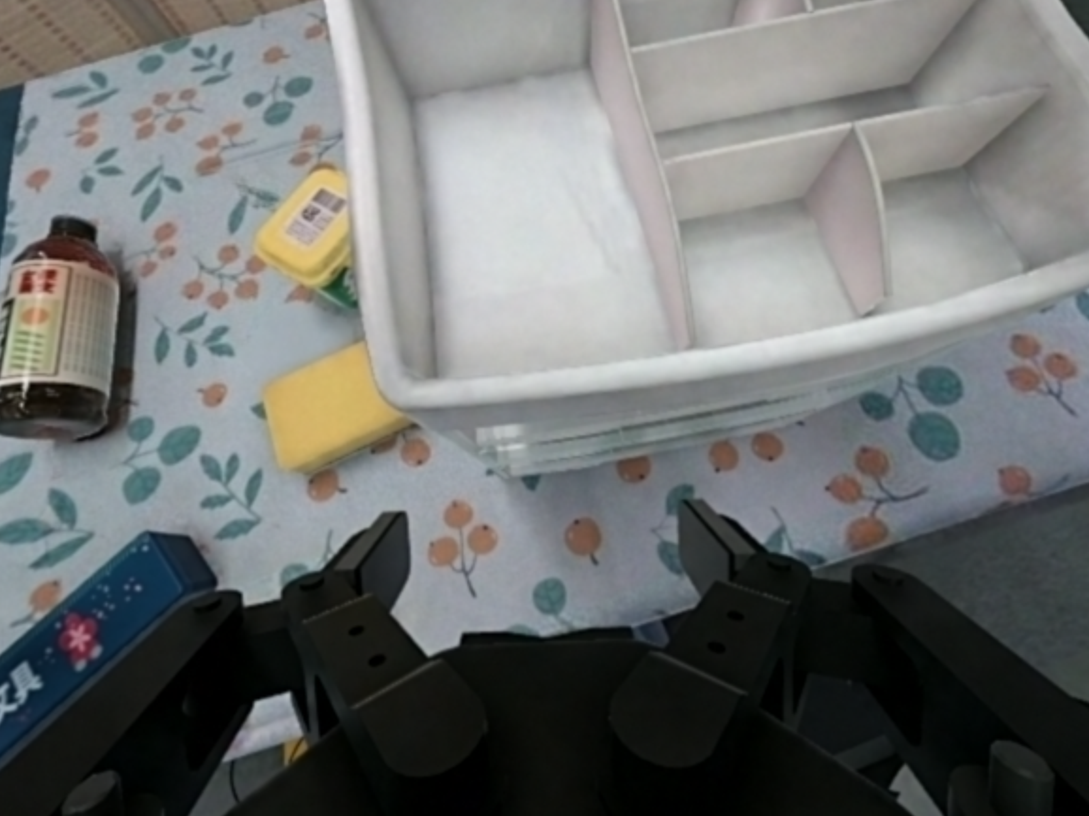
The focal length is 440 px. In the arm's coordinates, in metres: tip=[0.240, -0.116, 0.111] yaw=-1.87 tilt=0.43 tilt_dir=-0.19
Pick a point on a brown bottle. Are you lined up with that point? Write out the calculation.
Brown bottle: at (51, 351)
Going straight down, the gripper lands at: (557, 525)
Error right in the image ≈ -0.367 m
Error up in the image ≈ 0.138 m
Image right, in the arm's axes = (cos(yaw), sin(yaw)) = (cos(-1.87), sin(-1.87)) = (-0.295, -0.956)
Image up, in the arm's axes = (-sin(yaw), cos(yaw)) = (0.956, -0.295)
Move = error right × image right + error up × image up = -0.367 × (-0.295, -0.956) + 0.138 × (0.956, -0.295) = (0.240, 0.310) m
Target = tip + move = (0.240, -0.116) + (0.240, 0.310) = (0.480, 0.194) m
Distance to move = √(0.240² + 0.310²) = 0.392 m
Lined up (within 0.02 m)? 0.392 ≥ 0.02, so no
